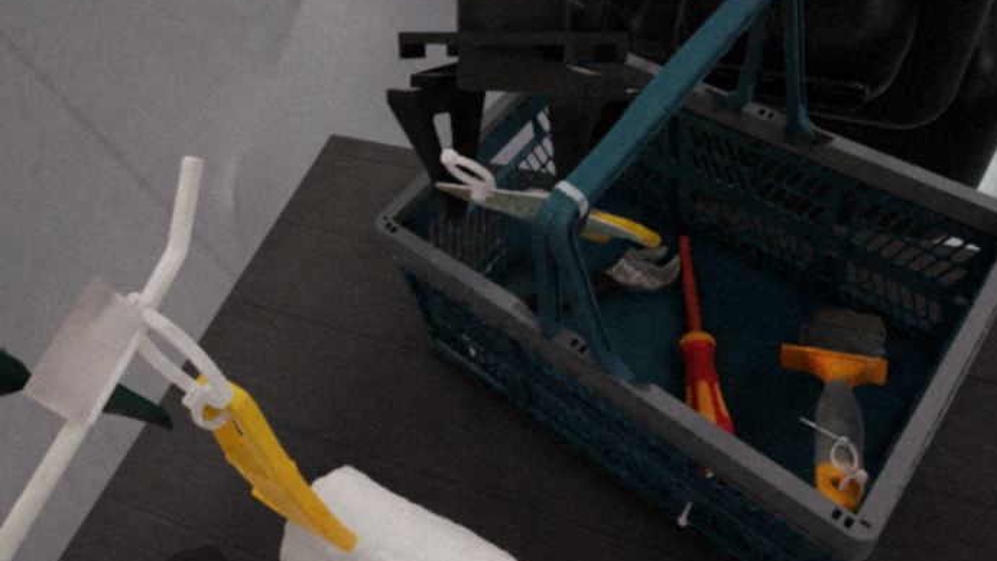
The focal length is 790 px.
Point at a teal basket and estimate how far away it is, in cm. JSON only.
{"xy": [610, 396], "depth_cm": 39.9}
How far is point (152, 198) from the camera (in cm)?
193.4
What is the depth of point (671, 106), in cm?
34.1
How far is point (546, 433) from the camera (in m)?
0.524
